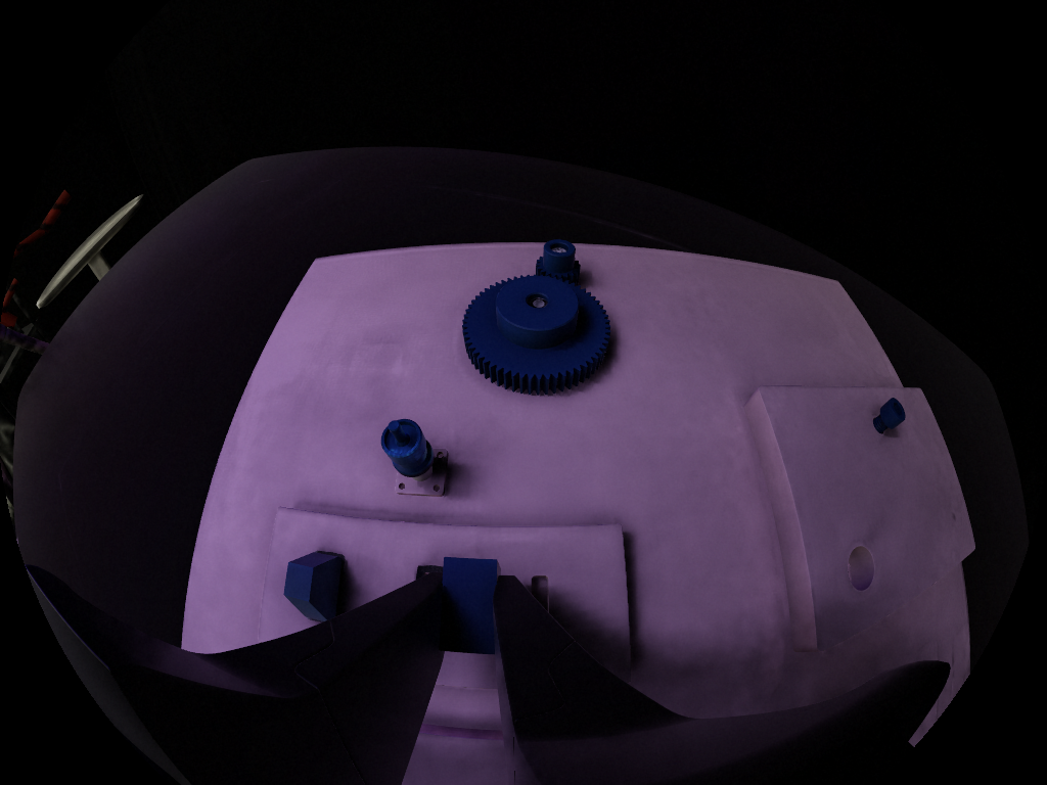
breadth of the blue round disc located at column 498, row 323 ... 5.9 cm.
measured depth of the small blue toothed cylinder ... 16.2 cm.
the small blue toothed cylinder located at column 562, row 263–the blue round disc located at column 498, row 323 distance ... 4.7 cm.
